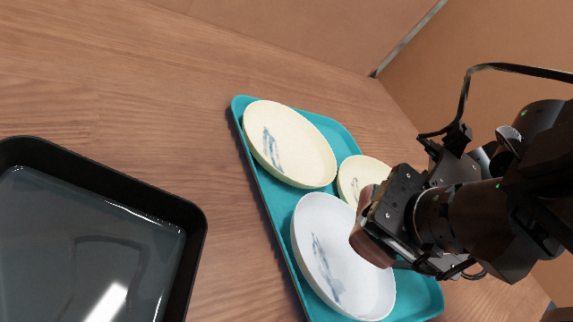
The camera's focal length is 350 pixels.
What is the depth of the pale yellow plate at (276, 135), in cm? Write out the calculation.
True size ≈ 18.3 cm
Edge pixels: (245, 109), (330, 183)
Size in the image = sqrt((330 - 245)^2 + (183 - 109)^2) = 113 px
Distance = focal length * true size / size in the image = 350 * 18.3 / 113 = 56.7 cm
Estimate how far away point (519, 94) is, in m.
0.92
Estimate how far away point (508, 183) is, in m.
0.20
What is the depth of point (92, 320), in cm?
26.8
